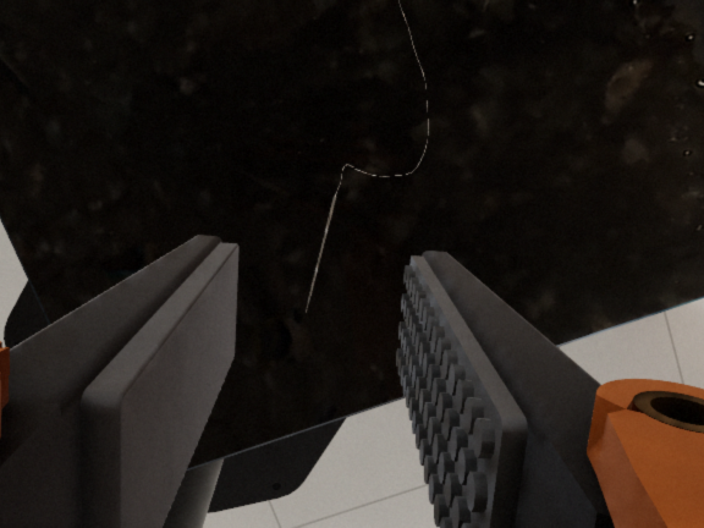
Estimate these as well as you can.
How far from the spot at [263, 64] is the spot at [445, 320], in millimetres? around 126 millimetres
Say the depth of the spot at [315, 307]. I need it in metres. around 0.195 metres
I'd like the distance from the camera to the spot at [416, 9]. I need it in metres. around 0.179 metres
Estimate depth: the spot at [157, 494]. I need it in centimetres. around 6.3 centimetres
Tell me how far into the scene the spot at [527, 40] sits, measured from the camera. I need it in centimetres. around 18.2 centimetres
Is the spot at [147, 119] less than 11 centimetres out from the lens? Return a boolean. false
